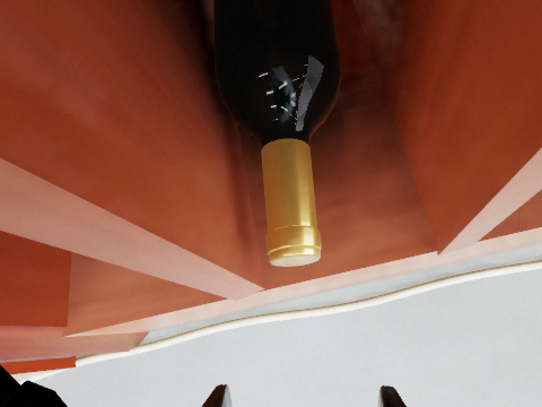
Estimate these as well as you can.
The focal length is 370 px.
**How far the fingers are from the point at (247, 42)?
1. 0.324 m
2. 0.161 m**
2

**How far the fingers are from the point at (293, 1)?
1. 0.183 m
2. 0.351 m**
1

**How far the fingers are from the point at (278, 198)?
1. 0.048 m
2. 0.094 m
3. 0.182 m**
2

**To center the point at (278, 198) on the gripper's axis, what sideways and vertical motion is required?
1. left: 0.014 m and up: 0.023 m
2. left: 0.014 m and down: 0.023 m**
1

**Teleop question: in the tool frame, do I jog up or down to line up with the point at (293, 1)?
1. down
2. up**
2

